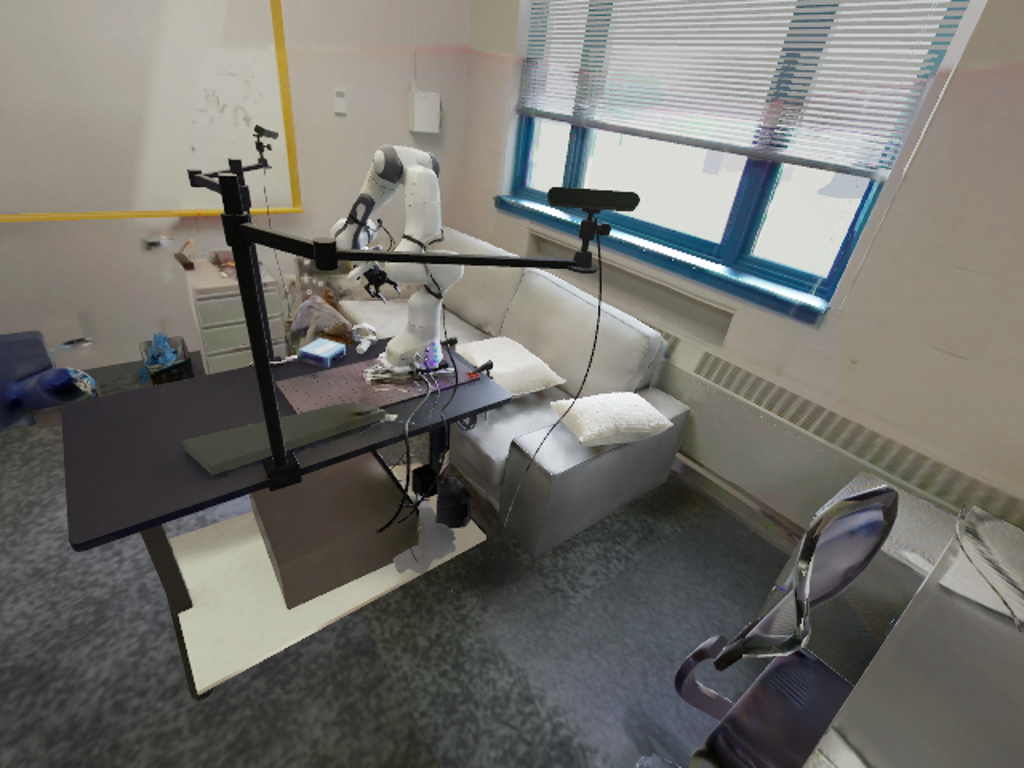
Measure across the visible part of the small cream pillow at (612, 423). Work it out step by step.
True size ≈ 21.3 cm
Endpoints: (609, 393), (614, 443)
Size in the image = √((614 - 609)² + (443 - 393)²) = 50 px
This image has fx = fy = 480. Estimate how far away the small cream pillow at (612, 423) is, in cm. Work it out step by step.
Distance from the camera = focal length × true size / size in the image = 480 × 21.3 / 50 = 204.5 cm
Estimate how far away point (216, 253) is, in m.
2.669
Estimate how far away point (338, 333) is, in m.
2.805
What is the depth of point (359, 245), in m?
1.780
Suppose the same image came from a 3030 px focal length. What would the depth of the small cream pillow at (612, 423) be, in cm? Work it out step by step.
Distance from the camera = focal length × true size / size in the image = 3030 × 21.3 / 50 = 1290.8 cm
